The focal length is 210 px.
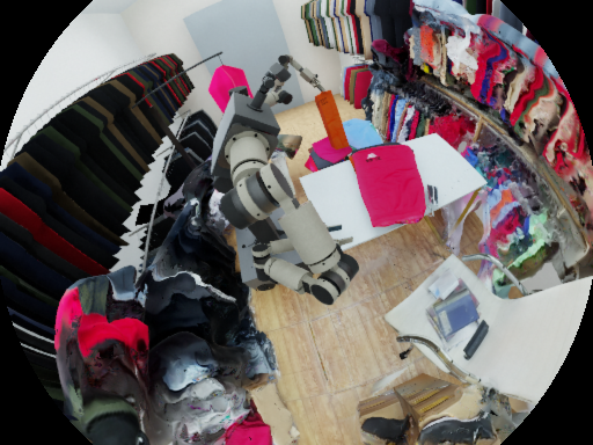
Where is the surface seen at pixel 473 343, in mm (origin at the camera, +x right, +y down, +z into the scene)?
(758, 519, 551)

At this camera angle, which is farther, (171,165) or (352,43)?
(171,165)

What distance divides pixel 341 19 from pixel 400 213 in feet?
6.12

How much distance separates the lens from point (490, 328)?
1.811 feet

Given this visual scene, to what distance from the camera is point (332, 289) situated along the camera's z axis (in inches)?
19.37

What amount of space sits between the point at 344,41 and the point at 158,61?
183.9cm

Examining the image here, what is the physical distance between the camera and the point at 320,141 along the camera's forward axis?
150.7 centimetres

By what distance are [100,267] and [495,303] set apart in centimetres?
174.9

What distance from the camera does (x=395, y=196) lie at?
2.604 feet

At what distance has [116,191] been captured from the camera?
73.1 centimetres

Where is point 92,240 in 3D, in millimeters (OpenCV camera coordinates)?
(-814, 71, 539)

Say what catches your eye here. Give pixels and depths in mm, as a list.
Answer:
- red shorts [392,190]: 813 mm
- blue book [462,314]: 639 mm
- black bar [477,338]: 552 mm
- white office chair [496,314]: 572 mm
- orange shorts [332,128]: 1288 mm

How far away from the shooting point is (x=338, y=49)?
1580 mm

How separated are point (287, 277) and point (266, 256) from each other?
128 millimetres

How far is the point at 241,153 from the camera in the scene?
562 millimetres

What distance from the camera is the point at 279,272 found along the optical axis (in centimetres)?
58.0

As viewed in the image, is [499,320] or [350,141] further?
[350,141]

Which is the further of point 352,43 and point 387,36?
point 352,43
